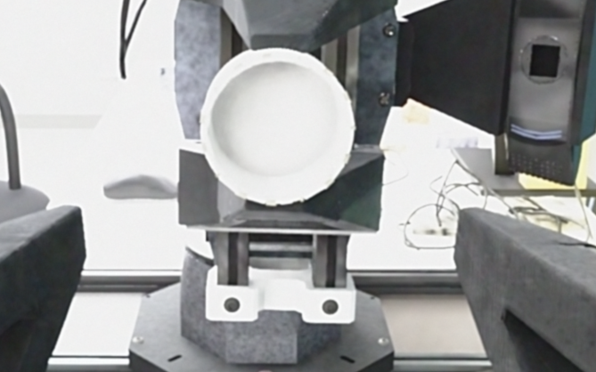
How far does the desk cables at pixel (413, 246) sit from the white bottle cap at pixel (249, 143)? Roughly is fine. Write numbers in words.
eighty centimetres
What distance separates the white bottle cap at pixel (249, 143) from the camera? Roughly is fine. Write numbers in words.
nineteen centimetres
Give the depth of the desk cables at pixel (413, 246) relative to the camera. Roughly is fine. Write numbers in words.
ninety-eight centimetres
camera to pixel (13, 311) longer than camera to pixel (556, 125)? Reply YES or NO.
NO
i need the depth for pixel (478, 219)
Roughly is fine. Write numbers in words.
fifteen centimetres
Who's farther from the camera here, pixel (588, 353) or pixel (395, 165)?
pixel (395, 165)
